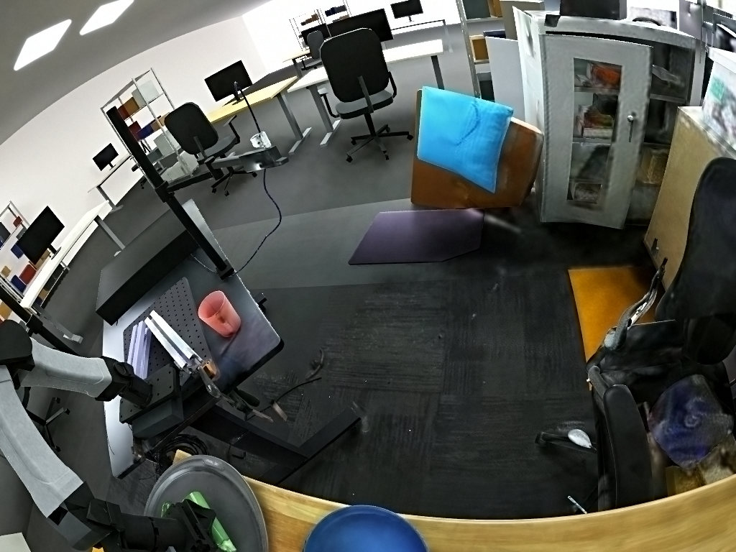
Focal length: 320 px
- between the spot at (x=453, y=181) and the pink cup located at (x=222, y=310) which is further from camera
- the spot at (x=453, y=181)
- between the spot at (x=483, y=343) and the spot at (x=169, y=281) which is further from camera
- the spot at (x=483, y=343)
- between the spot at (x=52, y=356) and the spot at (x=578, y=350) which is further from camera
- the spot at (x=578, y=350)
- between the spot at (x=690, y=180) and the spot at (x=370, y=298) which is further from camera
- the spot at (x=370, y=298)
- Can you measure the pink cup located at (x=222, y=310) to the spot at (x=483, y=343)? I need it in centimetres.
- 106.4 cm
- What is the distance between the spot at (x=52, y=356) and the spot at (x=578, y=350), measured point to point? I need it in centimetres.
- 160.5 cm
